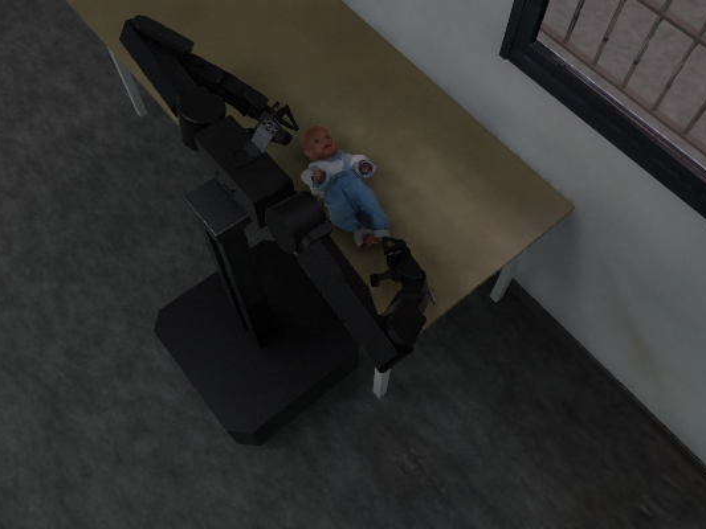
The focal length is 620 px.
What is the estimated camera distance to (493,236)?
6.321ft

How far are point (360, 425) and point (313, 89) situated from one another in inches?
50.37

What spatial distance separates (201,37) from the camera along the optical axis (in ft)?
7.621

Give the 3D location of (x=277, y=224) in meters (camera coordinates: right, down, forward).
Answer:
(-0.178, -0.095, 1.458)

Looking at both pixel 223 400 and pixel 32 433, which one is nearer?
pixel 223 400

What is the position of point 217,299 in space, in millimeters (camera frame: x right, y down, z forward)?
(-516, 134, 2376)

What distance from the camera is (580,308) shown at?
7.615 feet

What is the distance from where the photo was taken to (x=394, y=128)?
2125mm

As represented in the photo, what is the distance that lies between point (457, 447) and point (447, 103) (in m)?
1.291

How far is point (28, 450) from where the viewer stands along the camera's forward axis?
2.355m

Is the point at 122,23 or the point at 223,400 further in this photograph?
the point at 122,23

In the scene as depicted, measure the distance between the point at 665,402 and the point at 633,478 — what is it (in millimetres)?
323

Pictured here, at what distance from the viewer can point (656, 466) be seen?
232.0 cm

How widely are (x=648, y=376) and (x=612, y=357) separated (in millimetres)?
153

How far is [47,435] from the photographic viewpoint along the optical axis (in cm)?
238.0

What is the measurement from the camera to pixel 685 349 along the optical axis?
1967 mm

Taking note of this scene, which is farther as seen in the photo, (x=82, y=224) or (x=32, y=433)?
(x=82, y=224)
